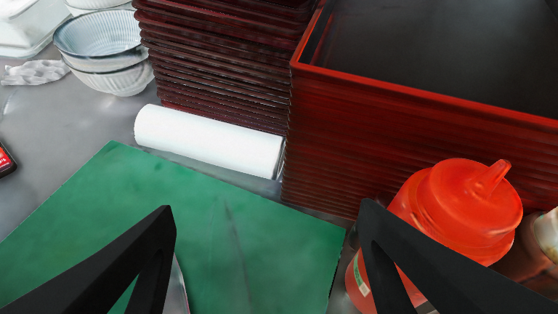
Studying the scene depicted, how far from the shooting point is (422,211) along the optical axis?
0.672ft

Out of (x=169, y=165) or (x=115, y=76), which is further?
(x=115, y=76)

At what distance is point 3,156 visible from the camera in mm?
442

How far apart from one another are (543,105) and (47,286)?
1.151ft

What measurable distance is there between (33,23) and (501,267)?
89.3cm

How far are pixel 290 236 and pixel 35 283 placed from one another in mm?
292

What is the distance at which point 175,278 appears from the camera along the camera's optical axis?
33.5 centimetres

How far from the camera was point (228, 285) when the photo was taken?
1.107 feet

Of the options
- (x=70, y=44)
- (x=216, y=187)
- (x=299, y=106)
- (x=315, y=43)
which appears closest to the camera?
(x=299, y=106)

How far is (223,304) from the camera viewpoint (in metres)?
0.324

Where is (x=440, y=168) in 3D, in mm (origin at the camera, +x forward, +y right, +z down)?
(206, 113, 8)

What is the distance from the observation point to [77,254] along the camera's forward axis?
0.350 metres

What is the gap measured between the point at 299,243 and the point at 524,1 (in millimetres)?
447

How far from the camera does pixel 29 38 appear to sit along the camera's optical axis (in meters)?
0.620

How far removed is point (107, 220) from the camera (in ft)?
1.245

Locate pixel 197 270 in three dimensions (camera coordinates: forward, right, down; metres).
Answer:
(0.346, -0.096, 0.132)

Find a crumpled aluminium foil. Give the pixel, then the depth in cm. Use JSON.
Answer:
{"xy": [18, 74], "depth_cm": 57.1}

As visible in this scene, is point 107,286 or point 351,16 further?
point 351,16
